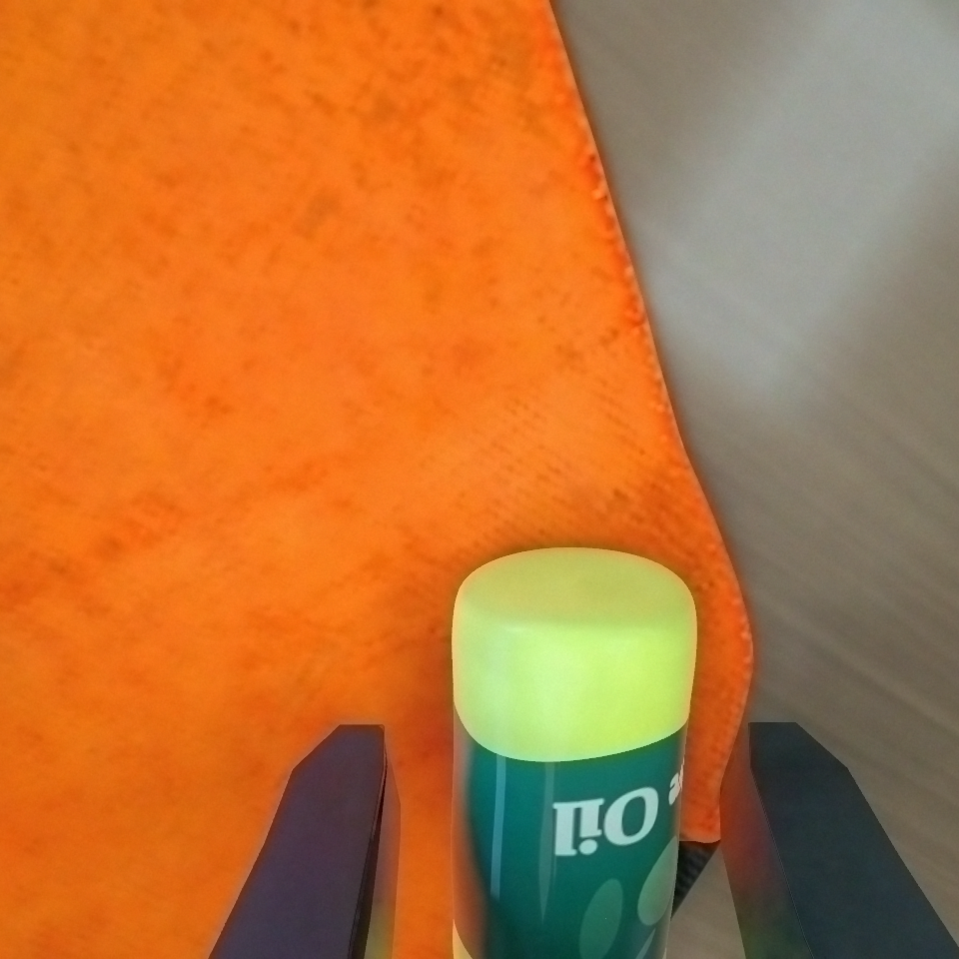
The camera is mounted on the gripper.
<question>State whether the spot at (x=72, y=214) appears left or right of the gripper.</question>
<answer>Left.</answer>
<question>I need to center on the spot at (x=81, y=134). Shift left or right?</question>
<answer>Left.</answer>
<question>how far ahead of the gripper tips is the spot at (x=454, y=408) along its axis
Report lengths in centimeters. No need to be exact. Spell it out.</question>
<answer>Three centimetres.</answer>
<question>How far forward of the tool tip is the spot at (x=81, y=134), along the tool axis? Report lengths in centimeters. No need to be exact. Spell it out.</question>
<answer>Four centimetres.</answer>
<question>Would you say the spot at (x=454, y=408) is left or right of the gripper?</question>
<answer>Left.</answer>
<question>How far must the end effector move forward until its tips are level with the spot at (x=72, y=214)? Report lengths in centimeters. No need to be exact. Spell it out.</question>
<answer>Four centimetres.</answer>
